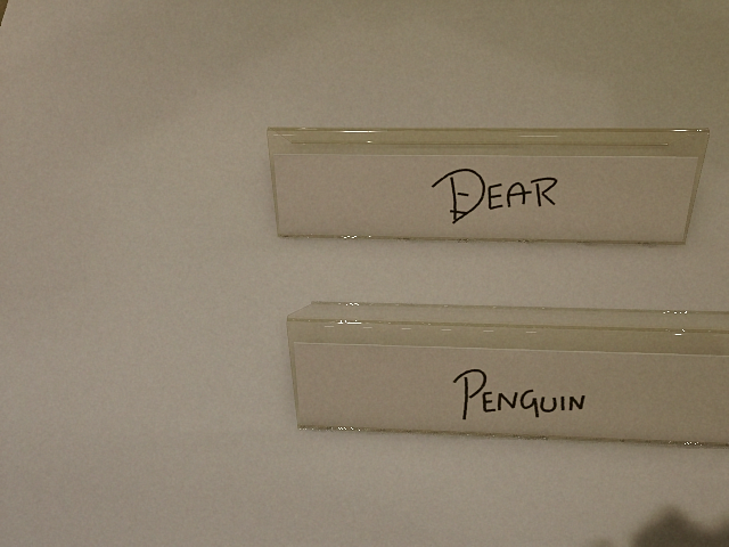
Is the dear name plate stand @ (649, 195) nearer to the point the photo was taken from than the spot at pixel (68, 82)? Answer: yes
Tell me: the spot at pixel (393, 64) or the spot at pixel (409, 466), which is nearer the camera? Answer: the spot at pixel (409, 466)
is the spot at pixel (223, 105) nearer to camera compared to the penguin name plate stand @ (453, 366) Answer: no
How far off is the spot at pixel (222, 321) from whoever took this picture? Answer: around 334 millimeters
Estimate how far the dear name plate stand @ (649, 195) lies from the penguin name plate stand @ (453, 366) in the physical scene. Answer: around 128 millimeters
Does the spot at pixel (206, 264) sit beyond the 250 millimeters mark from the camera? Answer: yes
